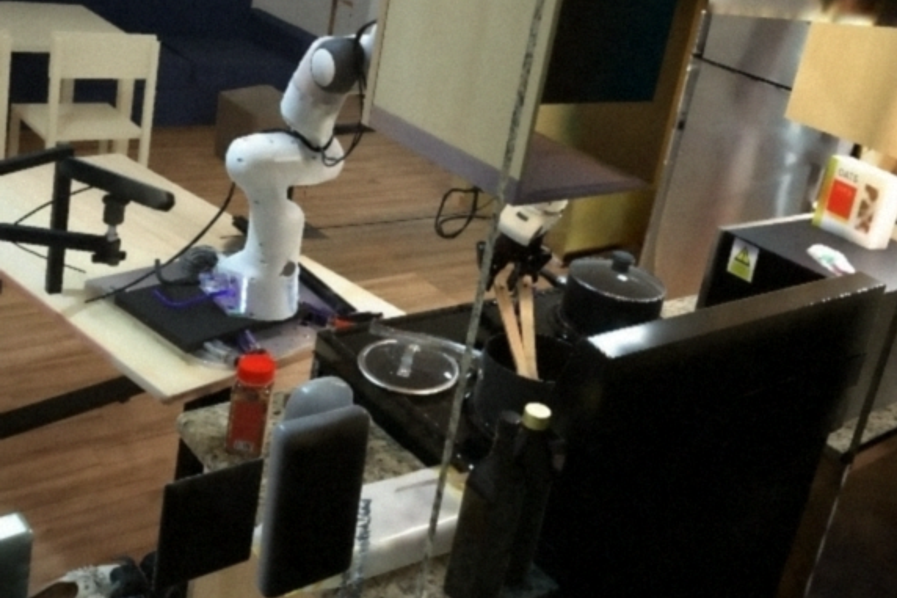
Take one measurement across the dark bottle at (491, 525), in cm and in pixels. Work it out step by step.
Physical size ≈ 7.7 cm
Endpoints: (458, 518), (515, 530)
Size in the image = √((515 - 458)² + (530 - 518)²) = 58 px
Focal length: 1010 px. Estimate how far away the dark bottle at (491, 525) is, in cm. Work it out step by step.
Distance from the camera = focal length × physical size / size in the image = 1010 × 7.7 / 58 = 134.1 cm
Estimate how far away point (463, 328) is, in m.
1.97
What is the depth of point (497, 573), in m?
1.32
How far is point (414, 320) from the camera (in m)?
1.96
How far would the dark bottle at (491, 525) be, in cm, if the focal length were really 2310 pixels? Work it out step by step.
Distance from the camera = focal length × physical size / size in the image = 2310 × 7.7 / 58 = 306.7 cm
